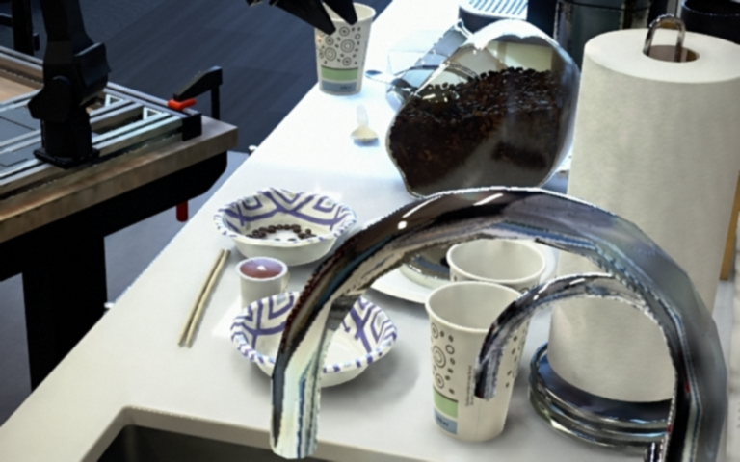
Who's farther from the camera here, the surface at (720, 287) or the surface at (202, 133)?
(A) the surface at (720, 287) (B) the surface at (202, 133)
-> B
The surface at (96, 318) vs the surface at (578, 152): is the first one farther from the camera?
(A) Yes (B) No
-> A
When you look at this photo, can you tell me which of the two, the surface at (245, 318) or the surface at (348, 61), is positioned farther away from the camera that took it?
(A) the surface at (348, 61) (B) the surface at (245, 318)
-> A
